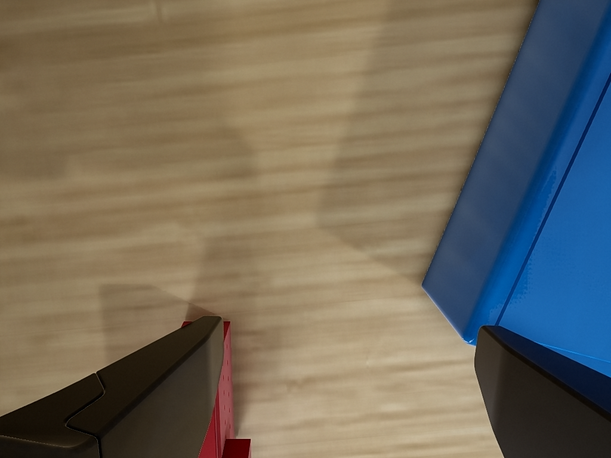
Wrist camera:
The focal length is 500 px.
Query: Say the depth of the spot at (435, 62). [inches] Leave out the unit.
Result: 6.0
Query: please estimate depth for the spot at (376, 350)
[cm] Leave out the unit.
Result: 17.6
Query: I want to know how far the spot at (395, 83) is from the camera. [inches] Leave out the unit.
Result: 6.1
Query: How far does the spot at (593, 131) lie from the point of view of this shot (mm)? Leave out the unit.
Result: 114
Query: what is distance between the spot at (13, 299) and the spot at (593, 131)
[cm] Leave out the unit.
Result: 17.9
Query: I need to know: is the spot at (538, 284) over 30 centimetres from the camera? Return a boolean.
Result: false
